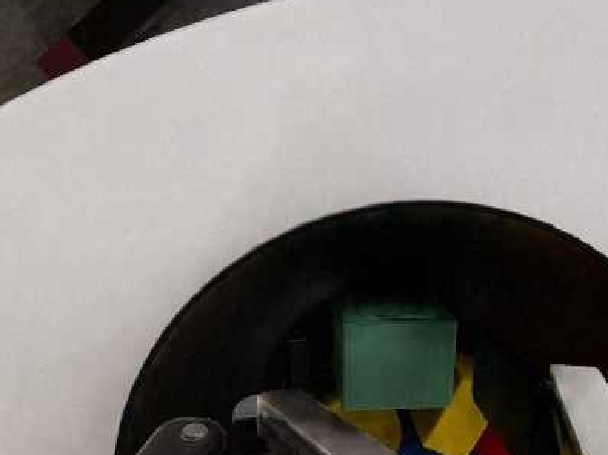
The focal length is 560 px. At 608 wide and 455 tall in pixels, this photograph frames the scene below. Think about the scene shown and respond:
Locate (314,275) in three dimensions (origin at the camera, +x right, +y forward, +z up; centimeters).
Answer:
(0.4, 20.3, -1.8)

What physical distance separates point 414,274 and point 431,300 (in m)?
0.016

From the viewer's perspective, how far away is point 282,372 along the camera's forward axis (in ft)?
0.709

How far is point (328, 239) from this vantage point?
0.184 m

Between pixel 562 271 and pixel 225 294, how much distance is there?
106 millimetres

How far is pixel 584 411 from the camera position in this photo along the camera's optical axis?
0.317ft

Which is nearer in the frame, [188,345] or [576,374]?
[576,374]

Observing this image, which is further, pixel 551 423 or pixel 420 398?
pixel 420 398

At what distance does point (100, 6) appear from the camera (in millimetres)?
807

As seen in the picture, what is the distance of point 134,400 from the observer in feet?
0.488

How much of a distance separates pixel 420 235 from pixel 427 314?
27mm

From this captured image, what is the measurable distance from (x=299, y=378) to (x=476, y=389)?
0.196ft

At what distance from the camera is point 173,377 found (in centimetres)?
17.9

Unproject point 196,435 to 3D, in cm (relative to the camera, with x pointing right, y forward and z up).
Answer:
(-2.1, 10.5, -4.0)

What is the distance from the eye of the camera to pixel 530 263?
182 millimetres

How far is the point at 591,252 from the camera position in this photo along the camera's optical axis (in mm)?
146
